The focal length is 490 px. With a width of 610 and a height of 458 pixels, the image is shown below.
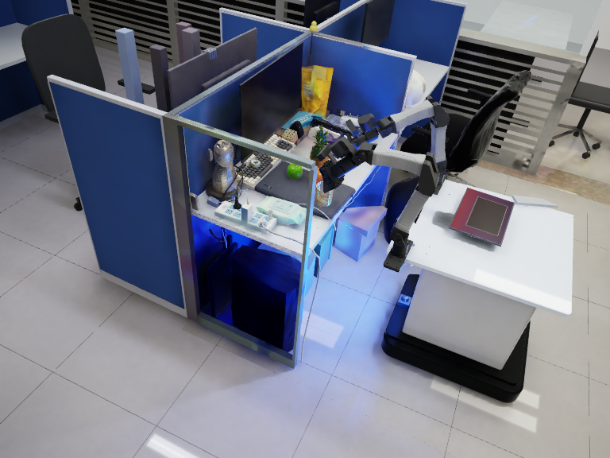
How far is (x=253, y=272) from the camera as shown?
2.275 meters

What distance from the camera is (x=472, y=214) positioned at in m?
2.170

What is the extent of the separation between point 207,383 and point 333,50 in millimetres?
1882

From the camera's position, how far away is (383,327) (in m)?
2.654

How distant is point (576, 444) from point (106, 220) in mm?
2464

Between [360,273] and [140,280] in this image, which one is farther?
[360,273]

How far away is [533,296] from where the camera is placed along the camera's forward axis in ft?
6.151

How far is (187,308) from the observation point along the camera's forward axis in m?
2.549

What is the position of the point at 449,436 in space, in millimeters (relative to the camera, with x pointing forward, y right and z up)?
(2196, 652, -940)

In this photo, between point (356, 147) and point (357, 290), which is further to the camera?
point (357, 290)

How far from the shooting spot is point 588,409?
2.355 m

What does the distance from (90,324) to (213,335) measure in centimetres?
64.0

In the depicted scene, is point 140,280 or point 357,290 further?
point 357,290

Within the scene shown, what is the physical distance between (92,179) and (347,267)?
4.994 feet

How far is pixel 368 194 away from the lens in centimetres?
314.3

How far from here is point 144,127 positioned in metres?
1.930

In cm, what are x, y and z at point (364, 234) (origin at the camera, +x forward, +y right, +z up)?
(289.2, 35.7, -3.6)
